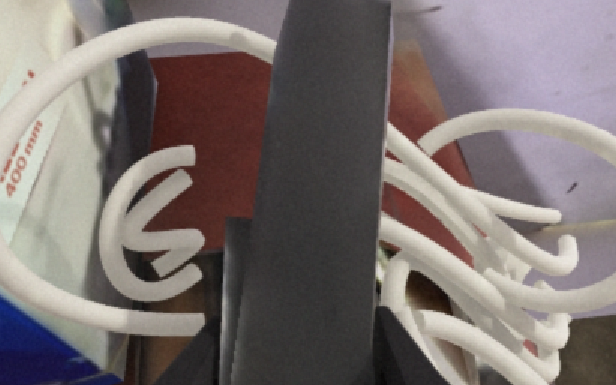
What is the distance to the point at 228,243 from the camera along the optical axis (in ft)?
0.412

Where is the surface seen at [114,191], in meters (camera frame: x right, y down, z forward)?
(-0.063, 0.000, 0.166)

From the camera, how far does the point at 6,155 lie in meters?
0.119

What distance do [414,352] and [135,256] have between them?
0.880 ft

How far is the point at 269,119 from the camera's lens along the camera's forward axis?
0.117m

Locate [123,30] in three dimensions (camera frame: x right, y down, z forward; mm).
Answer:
(-50, -44, 137)

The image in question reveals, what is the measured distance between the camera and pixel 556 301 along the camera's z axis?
0.144m

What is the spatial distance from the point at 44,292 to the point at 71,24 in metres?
0.179

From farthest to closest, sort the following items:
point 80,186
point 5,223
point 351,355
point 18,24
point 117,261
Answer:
point 80,186 > point 18,24 > point 5,223 > point 117,261 > point 351,355

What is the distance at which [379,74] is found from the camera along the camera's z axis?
0.396ft

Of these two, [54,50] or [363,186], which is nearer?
[363,186]

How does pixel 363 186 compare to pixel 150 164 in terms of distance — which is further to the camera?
pixel 150 164

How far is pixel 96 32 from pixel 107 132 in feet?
0.188

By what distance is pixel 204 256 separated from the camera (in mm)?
208

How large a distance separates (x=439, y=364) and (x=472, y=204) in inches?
2.52

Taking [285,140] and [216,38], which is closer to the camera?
[285,140]

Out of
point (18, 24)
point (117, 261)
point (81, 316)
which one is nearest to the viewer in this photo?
point (81, 316)

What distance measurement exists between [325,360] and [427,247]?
0.190 feet

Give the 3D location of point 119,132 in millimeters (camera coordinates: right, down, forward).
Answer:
(-118, -37, 317)

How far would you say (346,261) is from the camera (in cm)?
10.9

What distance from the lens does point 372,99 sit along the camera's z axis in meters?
0.119

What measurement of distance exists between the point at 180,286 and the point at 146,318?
34 mm

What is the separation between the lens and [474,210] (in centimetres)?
16.0
